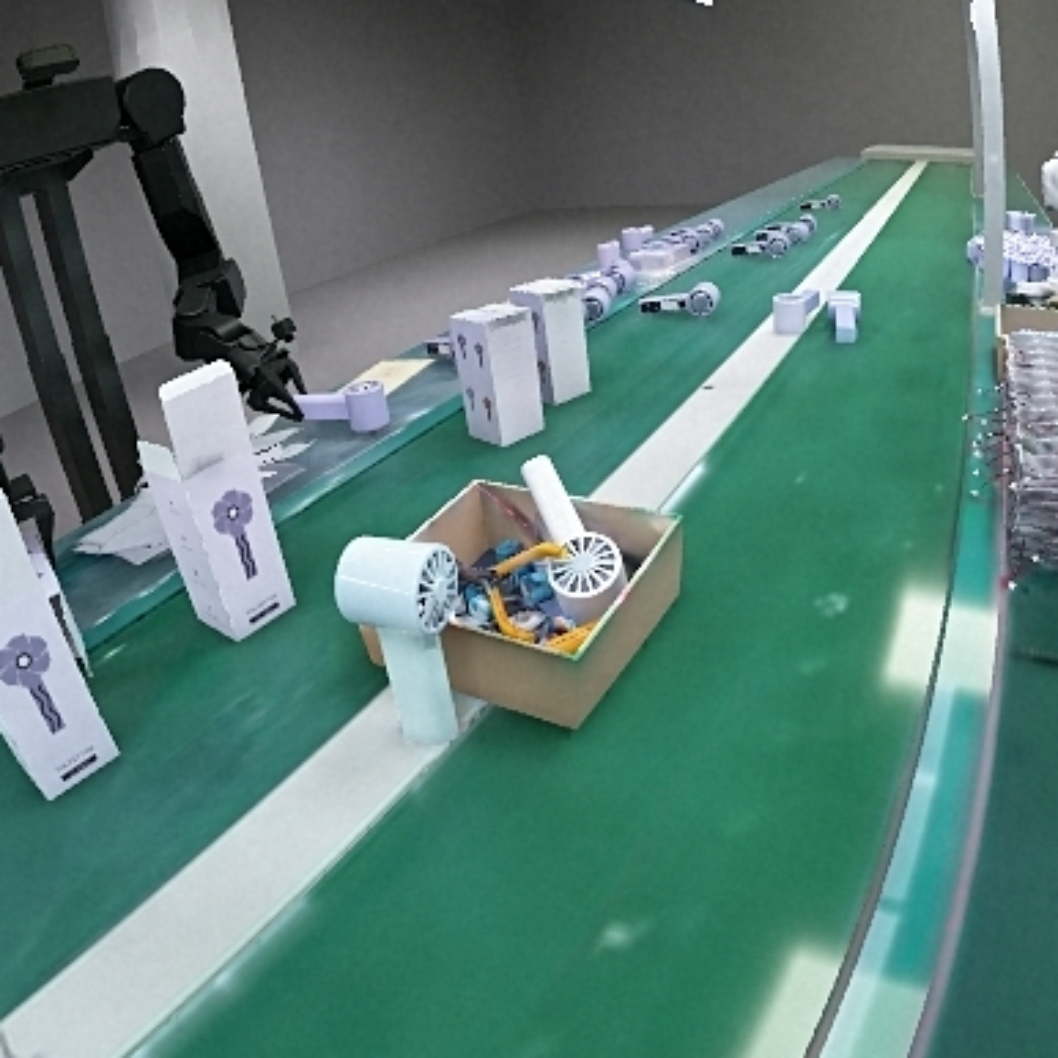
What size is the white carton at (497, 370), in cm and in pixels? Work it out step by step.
True size ≈ 17.8 cm
Endpoints: (488, 304), (508, 443)
Apparent size = sqrt((508 - 488)^2 + (443 - 304)^2) = 140 px
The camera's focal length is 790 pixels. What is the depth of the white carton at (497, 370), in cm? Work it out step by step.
Depth = focal length * true size / apparent size = 790 * 17.8 / 140 = 100.4 cm
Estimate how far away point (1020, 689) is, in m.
0.448
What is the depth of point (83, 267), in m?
1.233
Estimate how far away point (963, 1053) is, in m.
0.250
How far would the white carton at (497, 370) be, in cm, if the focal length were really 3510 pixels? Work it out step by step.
Depth = focal length * true size / apparent size = 3510 * 17.8 / 140 = 446.3 cm
